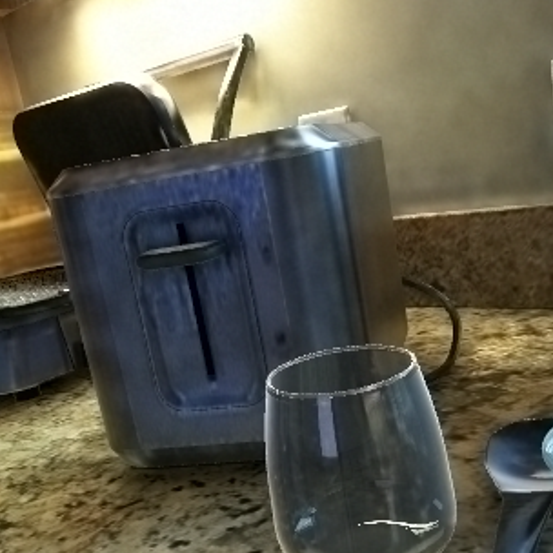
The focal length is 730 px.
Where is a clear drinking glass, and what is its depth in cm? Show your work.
Pixel: (337, 492)
Opposite edges: (267, 480), (445, 450)
Size in the image = sqrt((445 - 267)^2 + (480 - 450)^2) = 181 px
Real size ≈ 7.8 cm
Depth = focal length * real size / size in the image = 730 * 7.8 / 181 = 31.5 cm
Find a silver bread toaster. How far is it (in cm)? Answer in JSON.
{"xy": [266, 261], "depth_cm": 40.1}
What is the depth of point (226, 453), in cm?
44.2
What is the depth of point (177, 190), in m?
0.402
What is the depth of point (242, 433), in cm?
43.3
